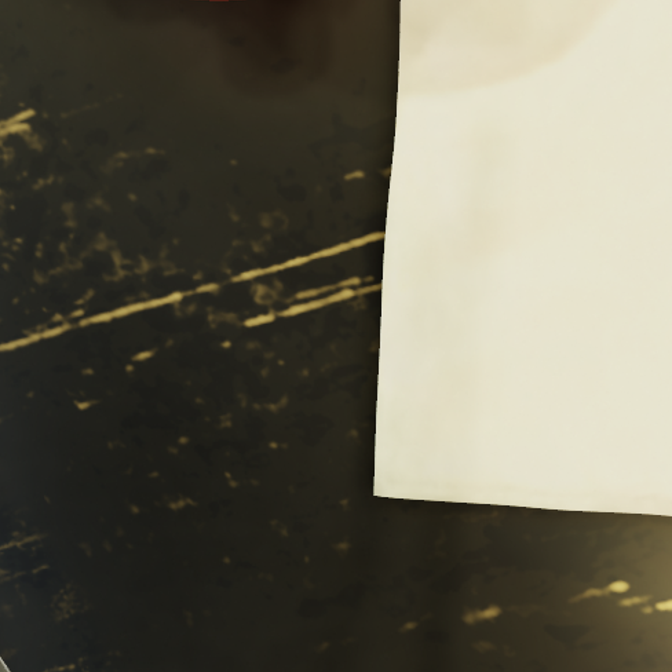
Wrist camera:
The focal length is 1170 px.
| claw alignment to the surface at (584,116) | 0.040m to the right, 0.059m up |
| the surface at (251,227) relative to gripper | 0.047m to the left, 0.031m up, 0.201m forward |
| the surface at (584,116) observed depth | 0.300m |
